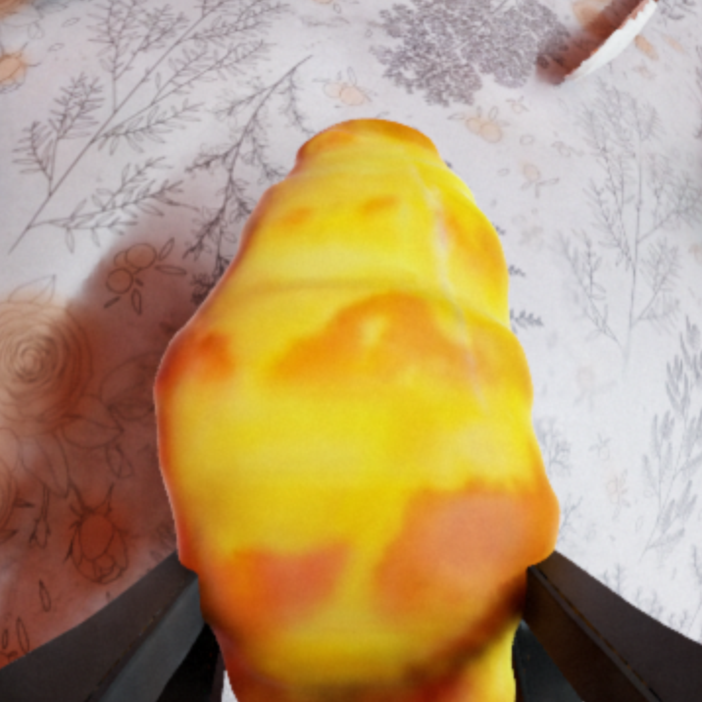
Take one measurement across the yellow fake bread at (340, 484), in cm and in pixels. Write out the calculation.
True size ≈ 5.3 cm
Endpoints: (174, 521), (537, 442)
Size in pixels = √((537 − 174)² + (521 − 442)²) = 371 px
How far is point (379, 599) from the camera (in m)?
0.074
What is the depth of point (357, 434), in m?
0.078
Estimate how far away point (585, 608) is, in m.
0.064
